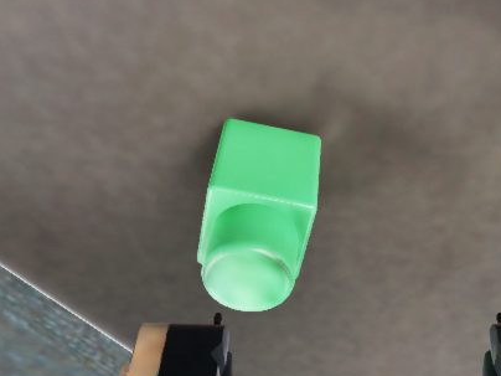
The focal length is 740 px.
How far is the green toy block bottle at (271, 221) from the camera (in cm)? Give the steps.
Real size ≈ 3.1 cm
Edge pixels: (204, 208), (310, 229)
Size in pixels = √((310 - 204)² + (229 - 208)²) = 108 px
Depth = focal length × real size / size in pixels = 740 × 3.1 / 108 = 21.2 cm
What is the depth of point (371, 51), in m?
0.218
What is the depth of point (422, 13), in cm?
21.1
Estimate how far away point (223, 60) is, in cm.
22.1
